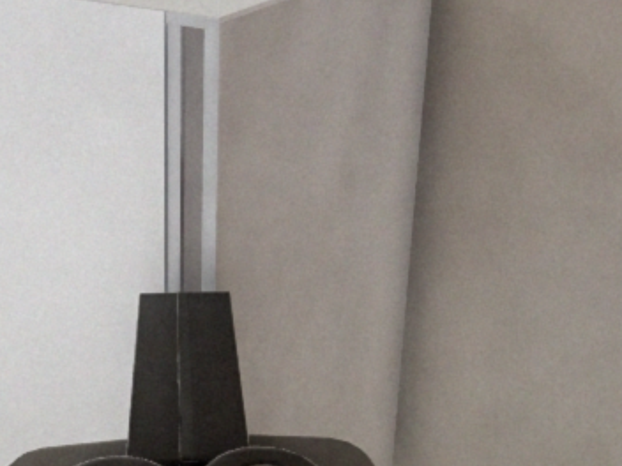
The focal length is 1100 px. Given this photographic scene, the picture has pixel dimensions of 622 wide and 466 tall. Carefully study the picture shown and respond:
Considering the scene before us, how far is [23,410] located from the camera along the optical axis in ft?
0.565

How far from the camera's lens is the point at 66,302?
0.524 ft

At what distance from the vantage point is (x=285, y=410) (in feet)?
0.580

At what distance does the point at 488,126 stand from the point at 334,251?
0.134ft

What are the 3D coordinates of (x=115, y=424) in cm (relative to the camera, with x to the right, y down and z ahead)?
(-2.9, 2.9, 16.3)

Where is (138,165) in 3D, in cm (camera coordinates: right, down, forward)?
(-2.3, -0.9, 14.5)

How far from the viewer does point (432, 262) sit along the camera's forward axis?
0.216 metres

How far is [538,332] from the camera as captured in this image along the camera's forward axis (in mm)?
211

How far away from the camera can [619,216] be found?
0.644 feet

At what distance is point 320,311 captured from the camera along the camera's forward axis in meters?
0.181

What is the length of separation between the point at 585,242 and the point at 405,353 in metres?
0.045

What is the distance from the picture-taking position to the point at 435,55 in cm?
20.1

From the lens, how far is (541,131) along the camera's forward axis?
19.7 centimetres

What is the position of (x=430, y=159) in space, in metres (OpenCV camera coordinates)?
(0.022, -0.014, 0.208)
